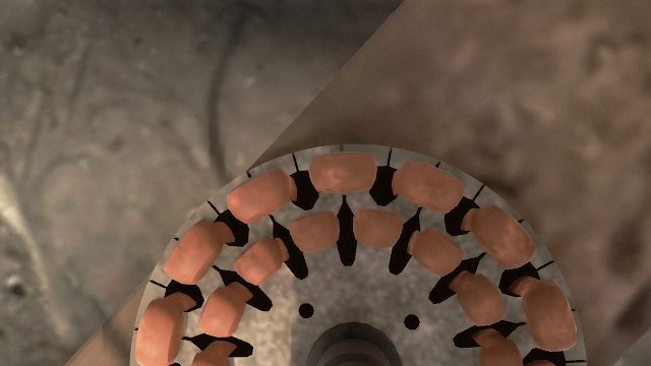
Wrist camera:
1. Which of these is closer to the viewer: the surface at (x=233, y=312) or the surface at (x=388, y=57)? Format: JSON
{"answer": "surface at (x=233, y=312)"}
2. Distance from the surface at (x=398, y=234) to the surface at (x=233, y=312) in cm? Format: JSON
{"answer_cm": 4.9}
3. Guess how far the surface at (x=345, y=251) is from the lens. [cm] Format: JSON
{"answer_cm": 15.8}
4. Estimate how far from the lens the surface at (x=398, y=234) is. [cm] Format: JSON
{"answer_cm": 14.1}
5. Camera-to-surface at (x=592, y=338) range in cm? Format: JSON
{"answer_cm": 15.4}
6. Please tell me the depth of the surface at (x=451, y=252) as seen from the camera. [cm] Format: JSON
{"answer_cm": 13.8}
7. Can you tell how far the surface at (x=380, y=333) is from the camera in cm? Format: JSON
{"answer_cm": 13.8}
